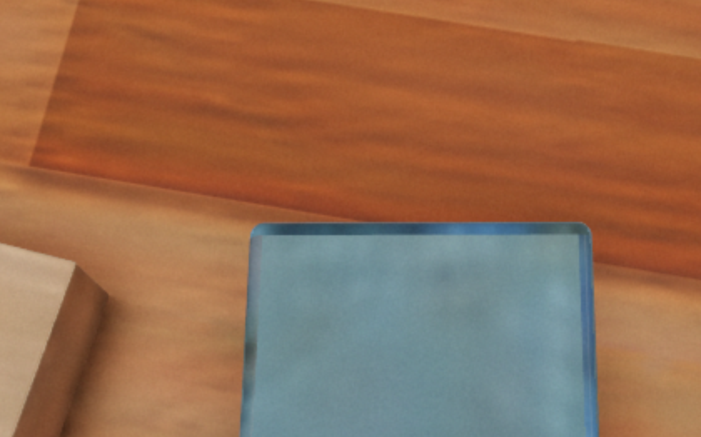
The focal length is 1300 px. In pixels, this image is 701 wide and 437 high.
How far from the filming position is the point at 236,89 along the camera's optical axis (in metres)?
0.162

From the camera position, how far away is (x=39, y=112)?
163mm

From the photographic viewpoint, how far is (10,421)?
13.7cm

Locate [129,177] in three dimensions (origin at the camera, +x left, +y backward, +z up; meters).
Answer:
(0.027, -0.160, 0.005)

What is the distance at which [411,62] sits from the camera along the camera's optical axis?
0.162 meters

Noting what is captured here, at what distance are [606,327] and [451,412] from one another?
54 mm

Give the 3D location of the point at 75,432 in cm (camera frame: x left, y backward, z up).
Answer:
(3.1, -15.1, -2.4)

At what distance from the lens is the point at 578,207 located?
15.4cm

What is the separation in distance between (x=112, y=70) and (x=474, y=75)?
45 millimetres

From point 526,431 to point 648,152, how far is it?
65 mm

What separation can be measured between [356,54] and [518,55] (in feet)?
0.066

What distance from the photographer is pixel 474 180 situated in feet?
0.513

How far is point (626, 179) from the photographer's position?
0.155m

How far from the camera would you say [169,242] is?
15.7 cm

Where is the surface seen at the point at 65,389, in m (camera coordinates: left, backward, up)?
(0.031, -0.148, -0.019)

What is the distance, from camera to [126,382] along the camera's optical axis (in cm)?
15.2
